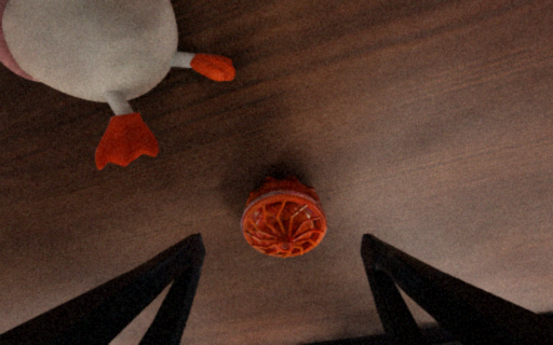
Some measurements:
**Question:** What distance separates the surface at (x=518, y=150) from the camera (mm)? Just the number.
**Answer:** 106

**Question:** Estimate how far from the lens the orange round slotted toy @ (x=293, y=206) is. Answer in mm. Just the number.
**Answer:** 98

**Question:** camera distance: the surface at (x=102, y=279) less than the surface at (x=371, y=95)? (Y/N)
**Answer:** N.

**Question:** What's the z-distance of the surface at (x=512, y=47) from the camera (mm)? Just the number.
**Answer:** 82

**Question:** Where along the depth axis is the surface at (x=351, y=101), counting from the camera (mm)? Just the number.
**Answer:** 93

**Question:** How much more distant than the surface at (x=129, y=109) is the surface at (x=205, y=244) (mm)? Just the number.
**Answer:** 86

